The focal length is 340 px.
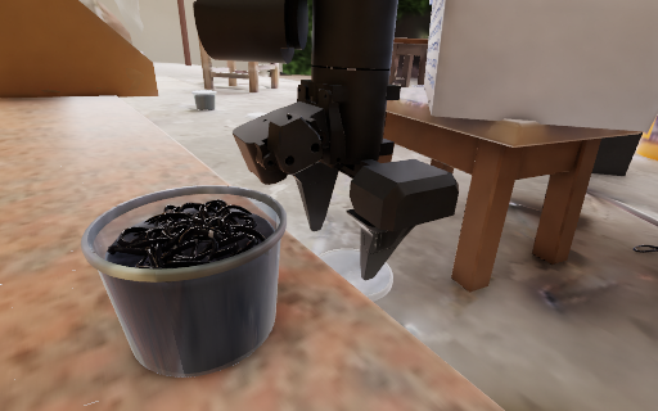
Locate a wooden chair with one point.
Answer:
(274, 76)

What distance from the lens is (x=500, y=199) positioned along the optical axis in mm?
285

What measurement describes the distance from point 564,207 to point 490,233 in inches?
4.18

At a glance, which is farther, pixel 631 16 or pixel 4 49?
pixel 4 49

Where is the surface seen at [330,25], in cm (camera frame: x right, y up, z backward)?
(0.1, 11.4, -21.2)

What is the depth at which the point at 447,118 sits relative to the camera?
0.943 ft

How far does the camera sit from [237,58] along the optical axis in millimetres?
243

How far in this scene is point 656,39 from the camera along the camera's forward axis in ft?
0.671

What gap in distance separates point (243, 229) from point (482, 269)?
24.4 cm

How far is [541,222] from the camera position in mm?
363

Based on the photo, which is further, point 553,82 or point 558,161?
point 558,161

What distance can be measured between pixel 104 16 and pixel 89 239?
109.3 cm

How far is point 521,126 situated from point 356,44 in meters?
0.126

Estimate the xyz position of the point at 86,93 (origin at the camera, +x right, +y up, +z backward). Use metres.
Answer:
(-0.620, 0.288, -0.865)

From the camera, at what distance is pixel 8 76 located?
781mm

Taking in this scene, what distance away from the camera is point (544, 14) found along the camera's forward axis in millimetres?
212

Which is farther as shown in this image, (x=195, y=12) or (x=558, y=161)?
(x=558, y=161)

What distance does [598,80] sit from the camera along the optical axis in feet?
0.724

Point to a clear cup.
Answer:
(204, 335)
